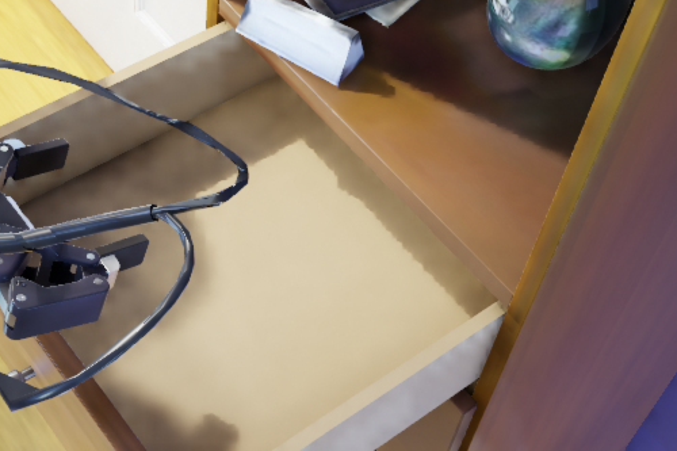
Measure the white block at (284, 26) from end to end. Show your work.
Real size: about 9.5 cm
Edges: (245, 7), (357, 63)
Size in the image = sqrt((357 - 245)^2 + (63 - 7)^2) = 125 px
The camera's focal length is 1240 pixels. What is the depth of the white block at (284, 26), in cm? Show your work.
Distance = focal length * real size / size in the image = 1240 * 9.5 / 125 = 94.2 cm
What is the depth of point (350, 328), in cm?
93.2
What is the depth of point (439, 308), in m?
0.950
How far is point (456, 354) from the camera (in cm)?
84.5
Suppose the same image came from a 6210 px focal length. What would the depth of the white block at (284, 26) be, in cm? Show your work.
Distance = focal length * real size / size in the image = 6210 * 9.5 / 125 = 472.0 cm
